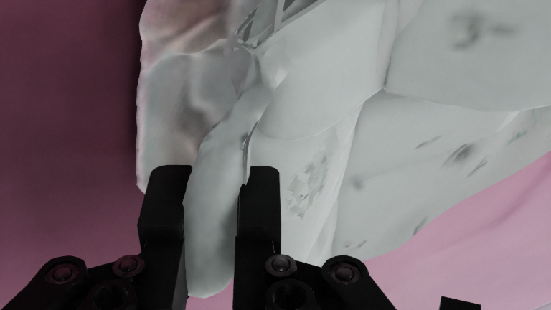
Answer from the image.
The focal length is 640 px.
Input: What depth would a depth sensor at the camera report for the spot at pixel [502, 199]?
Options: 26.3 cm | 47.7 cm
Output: 47.7 cm
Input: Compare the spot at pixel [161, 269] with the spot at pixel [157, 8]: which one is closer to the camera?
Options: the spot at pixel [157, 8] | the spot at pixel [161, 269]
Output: the spot at pixel [161, 269]
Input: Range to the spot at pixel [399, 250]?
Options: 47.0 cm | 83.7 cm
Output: 47.0 cm
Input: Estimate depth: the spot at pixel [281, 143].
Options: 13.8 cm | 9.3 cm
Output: 13.8 cm
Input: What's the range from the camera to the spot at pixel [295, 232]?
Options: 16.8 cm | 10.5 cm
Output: 16.8 cm
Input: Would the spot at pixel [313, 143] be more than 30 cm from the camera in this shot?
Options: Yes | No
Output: No
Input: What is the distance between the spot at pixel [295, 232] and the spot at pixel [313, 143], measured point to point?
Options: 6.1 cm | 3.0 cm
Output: 3.0 cm
